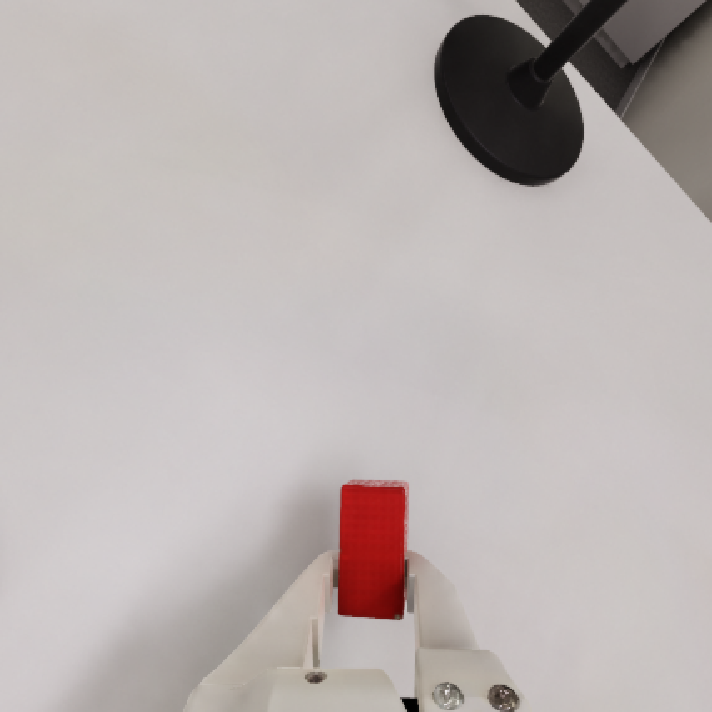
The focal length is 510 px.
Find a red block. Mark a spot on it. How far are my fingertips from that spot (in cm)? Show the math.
Where the fingertips would meet: at (381, 557), depth ≈ 17.2 cm
Red block: at (367, 592), depth ≈ 15.7 cm
Ahead = object depth − fingertip depth = 15.7 − 17.2 = -1.5 cm
Right of the fingertips ≈ -0.5 cm
Down from the fingertips ≈ 0.7 cm
Distance = √(ahead² + right² + down²) = √((-1.5)² + (-0.5)² + 0.7²) = 1.7 cm
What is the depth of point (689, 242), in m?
0.375
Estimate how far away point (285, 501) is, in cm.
21.1
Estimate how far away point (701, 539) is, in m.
0.316
